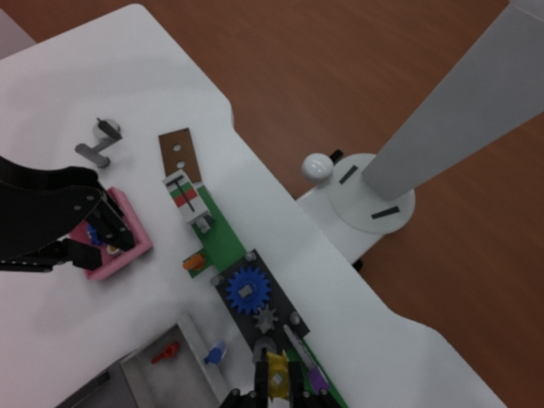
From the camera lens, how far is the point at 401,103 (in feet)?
4.24

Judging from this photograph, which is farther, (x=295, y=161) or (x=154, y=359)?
(x=295, y=161)

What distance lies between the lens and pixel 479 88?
358 millimetres

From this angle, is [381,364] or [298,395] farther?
[381,364]

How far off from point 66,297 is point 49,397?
0.10 metres

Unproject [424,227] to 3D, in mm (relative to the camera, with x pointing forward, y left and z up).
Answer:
(1035, -785, -118)

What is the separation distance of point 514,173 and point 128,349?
1801 millimetres

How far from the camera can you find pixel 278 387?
5.56 inches

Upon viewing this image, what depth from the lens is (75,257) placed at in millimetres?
156

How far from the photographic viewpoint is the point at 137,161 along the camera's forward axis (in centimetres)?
32.5

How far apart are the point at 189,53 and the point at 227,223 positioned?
1.72 metres

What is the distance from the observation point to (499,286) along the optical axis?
3.094ft

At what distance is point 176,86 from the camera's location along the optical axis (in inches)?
14.79

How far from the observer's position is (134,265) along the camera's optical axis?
274 mm

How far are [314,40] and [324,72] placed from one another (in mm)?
321

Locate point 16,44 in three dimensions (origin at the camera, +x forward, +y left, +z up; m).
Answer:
(0.937, 1.188, 0.740)

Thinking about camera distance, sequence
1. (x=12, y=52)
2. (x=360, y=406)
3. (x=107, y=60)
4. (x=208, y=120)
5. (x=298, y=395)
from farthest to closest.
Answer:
(x=12, y=52), (x=107, y=60), (x=208, y=120), (x=360, y=406), (x=298, y=395)
